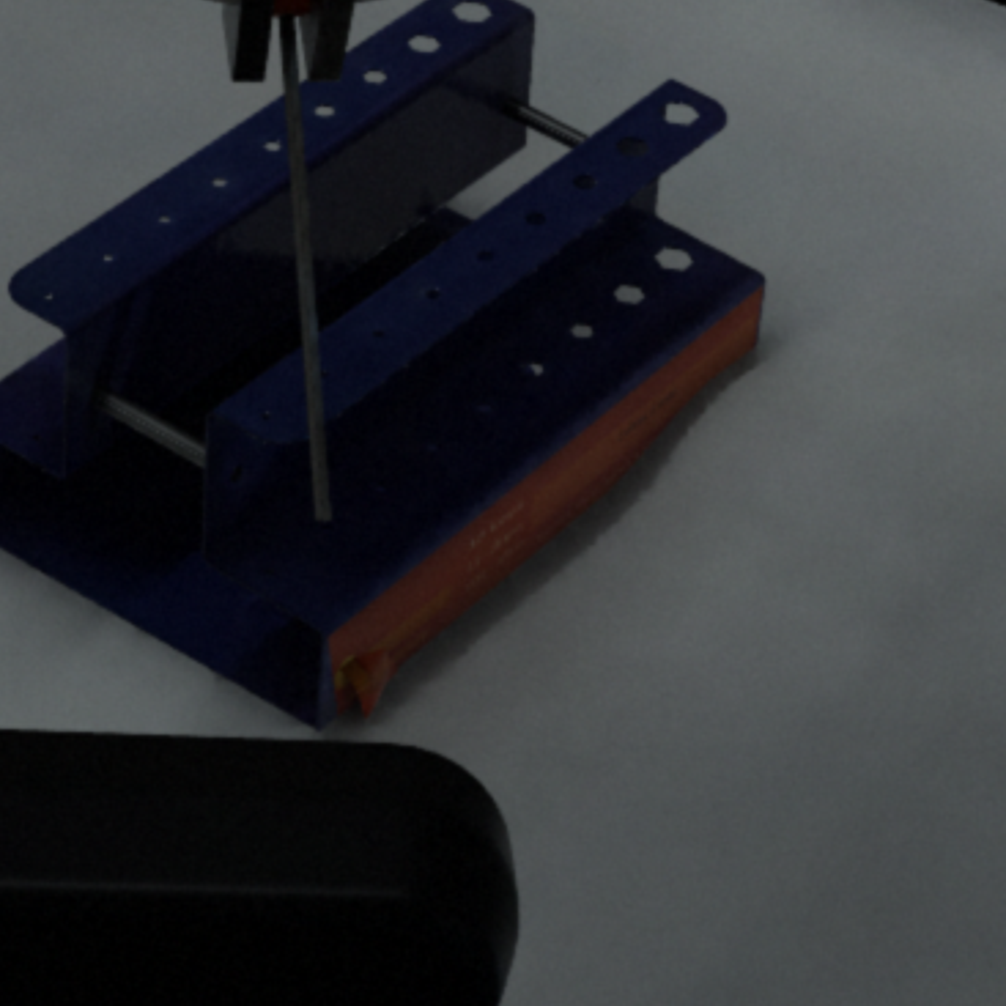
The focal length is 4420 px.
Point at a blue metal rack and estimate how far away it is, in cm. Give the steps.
Pixel: (245, 582)
Endpoints: (190, 156), (547, 540)
Size in pixels = √((547 - 190)² + (540 - 156)²) = 524 px
Actual size ≈ 13.5 cm
Distance from the camera = focal length × actual size / size in pixels = 4420 × 13.5 / 524 = 113.9 cm
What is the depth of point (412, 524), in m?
1.101
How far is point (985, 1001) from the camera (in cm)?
103.6
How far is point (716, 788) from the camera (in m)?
1.085
